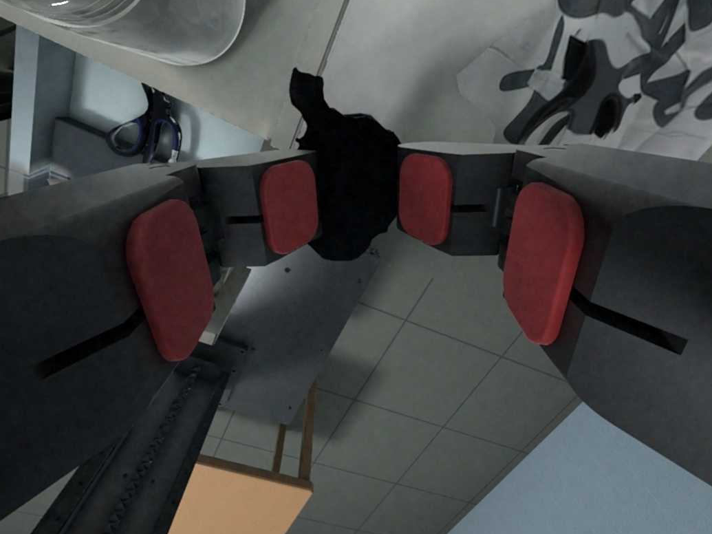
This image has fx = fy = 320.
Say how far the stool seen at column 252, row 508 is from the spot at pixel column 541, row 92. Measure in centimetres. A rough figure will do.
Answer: ~114 centimetres
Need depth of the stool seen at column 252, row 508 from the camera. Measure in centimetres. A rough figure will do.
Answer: ~92 centimetres
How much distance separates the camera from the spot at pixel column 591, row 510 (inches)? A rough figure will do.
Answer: ~52 inches
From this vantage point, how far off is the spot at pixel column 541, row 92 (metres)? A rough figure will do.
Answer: ~0.21 metres
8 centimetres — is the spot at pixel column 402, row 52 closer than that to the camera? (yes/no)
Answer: no
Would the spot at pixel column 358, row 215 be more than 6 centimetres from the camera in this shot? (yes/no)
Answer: yes
